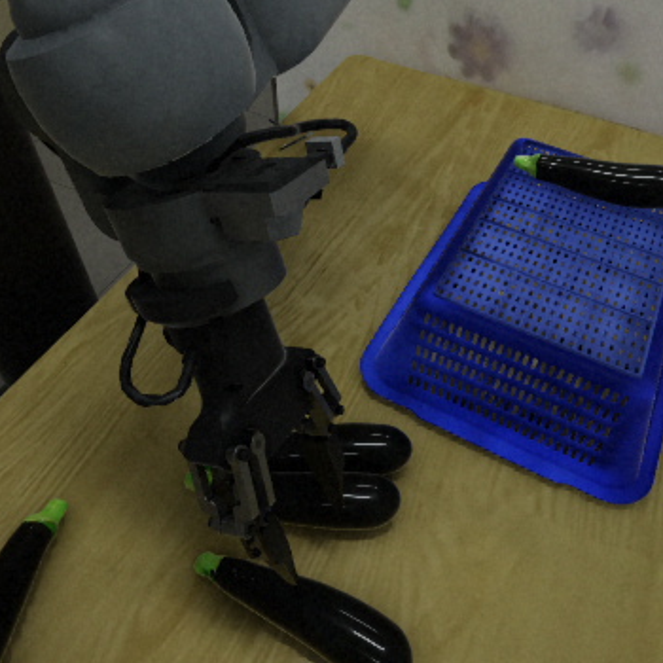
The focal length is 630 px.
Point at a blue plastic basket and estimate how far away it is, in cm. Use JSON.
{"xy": [652, 398], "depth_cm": 47.0}
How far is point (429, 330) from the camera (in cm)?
51.7
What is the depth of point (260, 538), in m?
0.340
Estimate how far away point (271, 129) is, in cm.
29.4
